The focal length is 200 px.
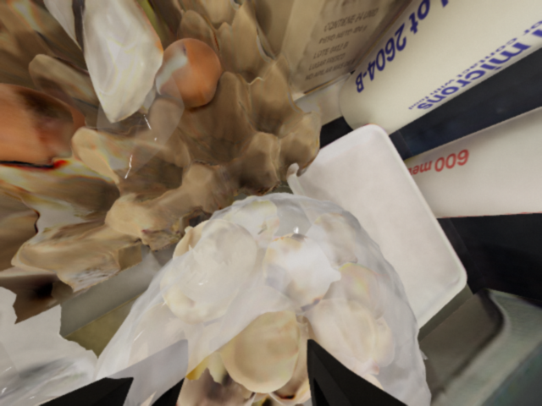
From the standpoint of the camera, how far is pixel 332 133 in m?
0.26

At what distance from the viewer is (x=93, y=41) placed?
0.383ft

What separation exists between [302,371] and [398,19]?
0.28m

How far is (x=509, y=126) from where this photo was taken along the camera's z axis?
0.16 meters

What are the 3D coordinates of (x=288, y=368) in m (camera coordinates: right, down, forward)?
(0.008, 0.075, 0.092)

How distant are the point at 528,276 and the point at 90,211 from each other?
482mm

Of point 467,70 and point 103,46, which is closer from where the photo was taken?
point 103,46

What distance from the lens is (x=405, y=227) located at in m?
0.23

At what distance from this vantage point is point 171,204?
146mm

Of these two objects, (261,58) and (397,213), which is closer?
(261,58)

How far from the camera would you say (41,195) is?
0.411 ft

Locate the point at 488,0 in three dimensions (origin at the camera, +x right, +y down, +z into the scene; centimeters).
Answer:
(12.9, -12.0, 12.0)

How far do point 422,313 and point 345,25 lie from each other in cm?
27.6

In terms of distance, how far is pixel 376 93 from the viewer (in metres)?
0.21

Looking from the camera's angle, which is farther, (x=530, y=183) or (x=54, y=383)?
(x=530, y=183)

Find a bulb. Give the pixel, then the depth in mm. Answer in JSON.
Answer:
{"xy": [192, 238], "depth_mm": 96}

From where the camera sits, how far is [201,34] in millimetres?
143

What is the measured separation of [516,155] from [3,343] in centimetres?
35.7
